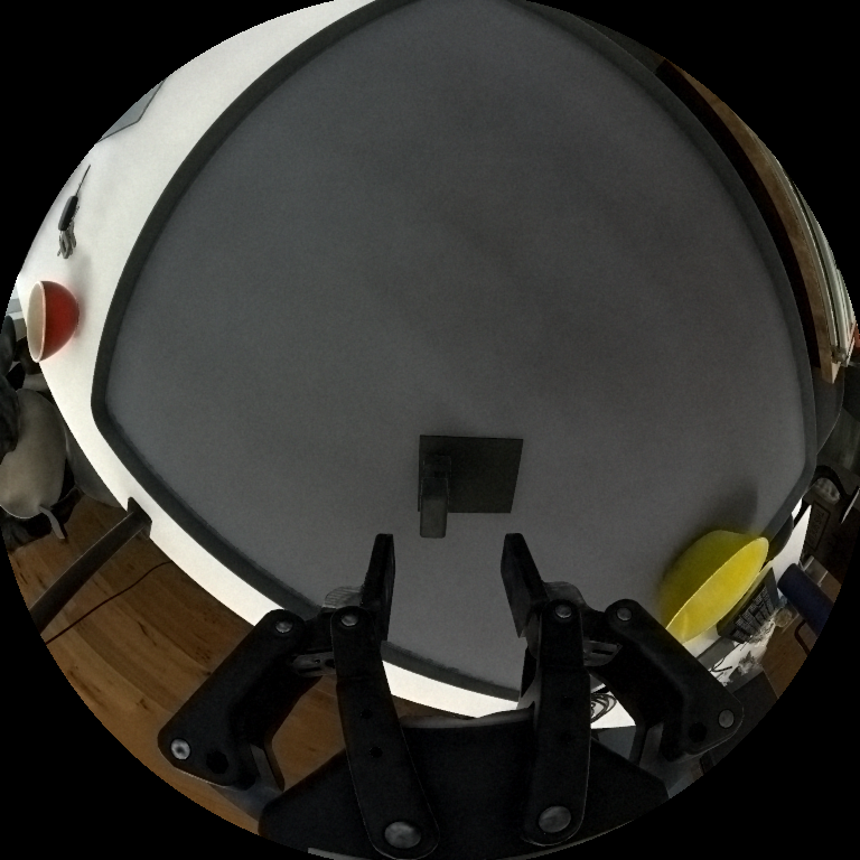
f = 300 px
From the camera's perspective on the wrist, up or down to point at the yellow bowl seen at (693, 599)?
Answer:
It's down.
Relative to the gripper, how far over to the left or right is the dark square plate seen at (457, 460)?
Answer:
About 11 mm right.
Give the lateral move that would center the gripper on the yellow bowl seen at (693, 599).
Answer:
359 mm right to line up with the yellow bowl seen at (693, 599).
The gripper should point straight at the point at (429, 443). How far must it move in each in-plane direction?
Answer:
I'd say 9 mm left and 9 mm up.
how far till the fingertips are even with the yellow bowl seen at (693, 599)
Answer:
Still 74 mm.
